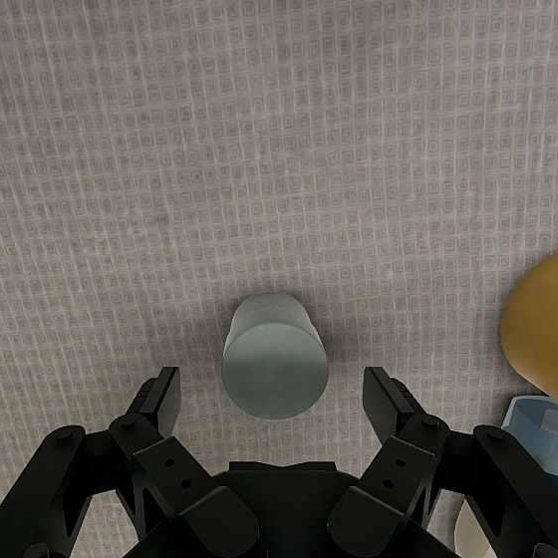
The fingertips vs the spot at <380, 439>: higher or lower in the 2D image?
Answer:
Higher.
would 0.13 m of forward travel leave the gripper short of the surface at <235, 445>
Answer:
No.
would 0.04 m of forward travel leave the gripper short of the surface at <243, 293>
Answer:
Yes.
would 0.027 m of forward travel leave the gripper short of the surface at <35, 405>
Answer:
Yes.
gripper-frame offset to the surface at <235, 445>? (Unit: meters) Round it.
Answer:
0.02 to the left / 0.08 down / 0.06 forward
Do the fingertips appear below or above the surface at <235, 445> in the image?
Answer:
Above.
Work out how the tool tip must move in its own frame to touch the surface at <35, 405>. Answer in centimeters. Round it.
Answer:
15 to the left / 5 down / 6 forward
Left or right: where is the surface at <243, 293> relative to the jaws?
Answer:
left
